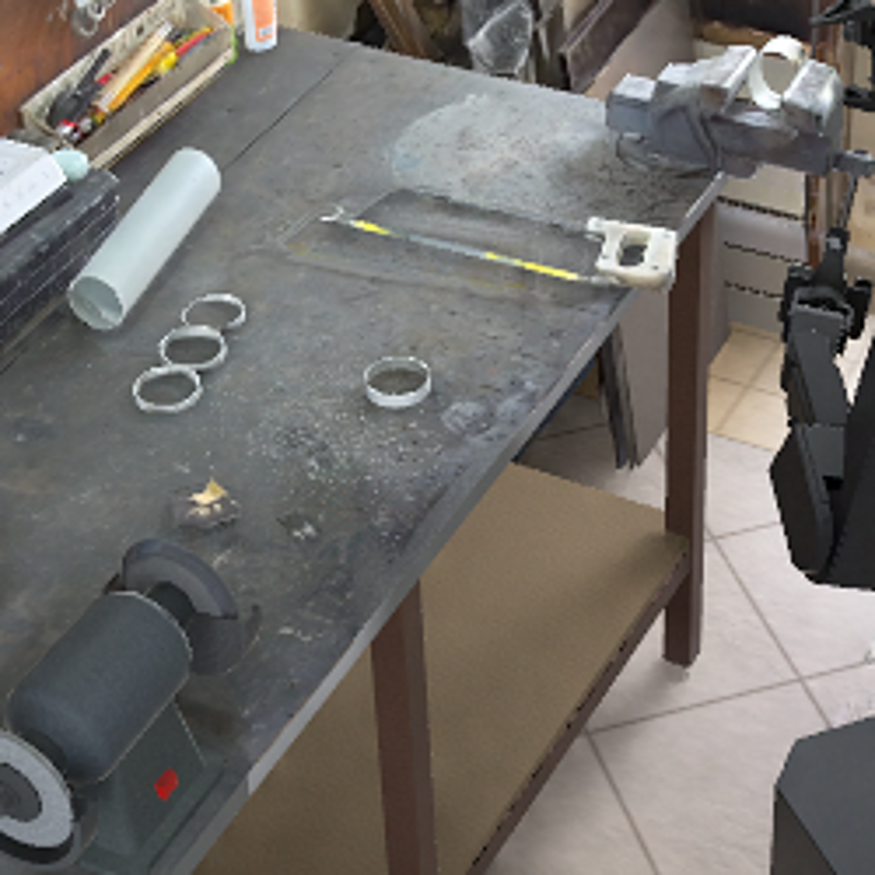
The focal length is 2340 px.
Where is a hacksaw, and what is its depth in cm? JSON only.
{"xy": [659, 239], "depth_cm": 282.6}
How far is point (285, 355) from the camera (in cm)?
271.7
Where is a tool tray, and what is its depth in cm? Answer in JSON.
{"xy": [40, 113], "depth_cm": 297.9}
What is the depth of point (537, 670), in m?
3.17
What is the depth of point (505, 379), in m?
2.65
